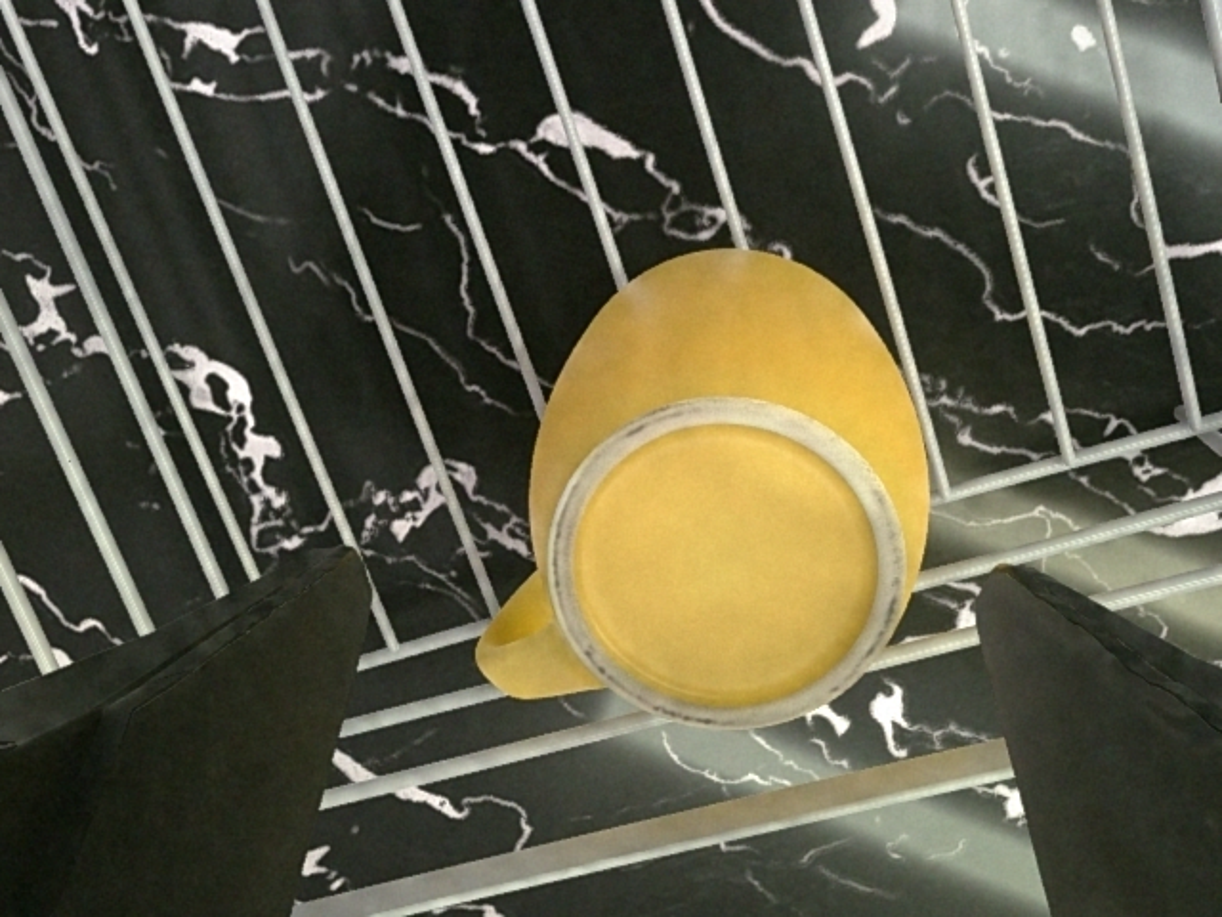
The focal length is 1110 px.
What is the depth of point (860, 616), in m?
0.17
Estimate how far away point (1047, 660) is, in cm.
12.5
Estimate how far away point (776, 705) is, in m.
0.18
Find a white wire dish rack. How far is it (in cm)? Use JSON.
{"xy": [405, 891], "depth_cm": 21.2}
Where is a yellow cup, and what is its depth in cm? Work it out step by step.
Pixel: (768, 598)
Endpoints: (536, 444), (921, 556)
Apparent span = √((921 − 536)² + (556 − 444)²) = 401 px
Physical span ≈ 6.6 cm
Depth = focal length × physical span ÷ apparent span = 1110 × 6.6 ÷ 401 = 18.3 cm
